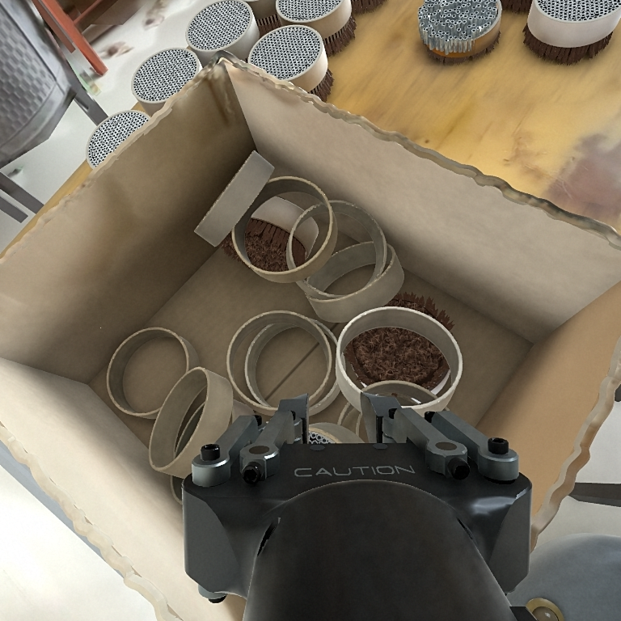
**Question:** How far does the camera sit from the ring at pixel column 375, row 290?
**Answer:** 357 mm or so.

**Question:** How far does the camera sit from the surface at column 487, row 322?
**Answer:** 396 mm or so.

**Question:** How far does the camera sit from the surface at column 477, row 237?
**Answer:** 307 mm or so.

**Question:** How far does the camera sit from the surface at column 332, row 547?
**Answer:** 69 mm or so.

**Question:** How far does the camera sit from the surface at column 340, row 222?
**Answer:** 444 mm or so.

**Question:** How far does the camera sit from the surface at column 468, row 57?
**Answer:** 511 mm or so.

